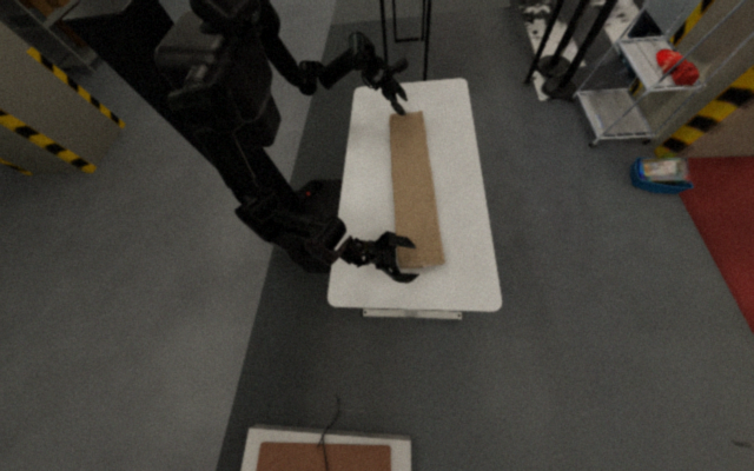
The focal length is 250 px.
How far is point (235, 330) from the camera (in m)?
1.690
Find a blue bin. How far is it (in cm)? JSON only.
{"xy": [645, 186], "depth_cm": 176.6}
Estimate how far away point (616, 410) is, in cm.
129.2
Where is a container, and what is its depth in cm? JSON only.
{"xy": [642, 177], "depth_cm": 177.7}
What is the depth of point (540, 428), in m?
1.296
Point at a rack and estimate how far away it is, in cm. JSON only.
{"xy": [648, 86], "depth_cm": 157.2}
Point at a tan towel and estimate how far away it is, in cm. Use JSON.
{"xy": [412, 143], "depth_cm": 116.5}
